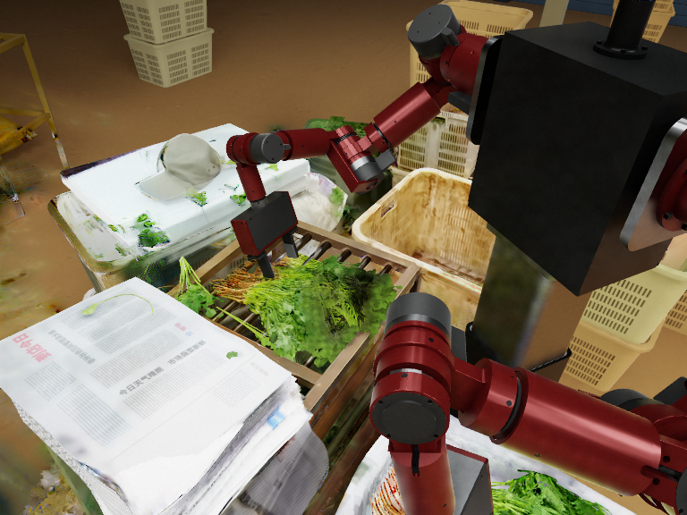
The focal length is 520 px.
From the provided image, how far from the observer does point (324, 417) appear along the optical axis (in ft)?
3.81

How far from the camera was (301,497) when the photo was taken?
897 millimetres

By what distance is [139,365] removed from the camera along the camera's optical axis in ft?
2.68

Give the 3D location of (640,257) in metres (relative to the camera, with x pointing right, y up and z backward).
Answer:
(0.465, 0.001, -0.808)

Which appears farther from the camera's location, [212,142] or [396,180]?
[396,180]

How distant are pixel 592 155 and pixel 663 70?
13.2cm

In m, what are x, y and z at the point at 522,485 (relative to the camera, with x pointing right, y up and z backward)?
(0.285, -0.363, -0.819)

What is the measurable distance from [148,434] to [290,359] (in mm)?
349

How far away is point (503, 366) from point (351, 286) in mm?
700

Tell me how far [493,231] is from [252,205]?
503 millimetres

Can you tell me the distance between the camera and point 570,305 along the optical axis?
0.95 metres

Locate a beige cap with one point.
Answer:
[184,167]

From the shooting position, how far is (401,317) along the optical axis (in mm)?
422

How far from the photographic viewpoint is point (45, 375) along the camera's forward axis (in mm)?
801

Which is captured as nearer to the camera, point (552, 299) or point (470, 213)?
point (552, 299)

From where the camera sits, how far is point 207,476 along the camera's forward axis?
69.3cm

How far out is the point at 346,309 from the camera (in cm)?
107.5
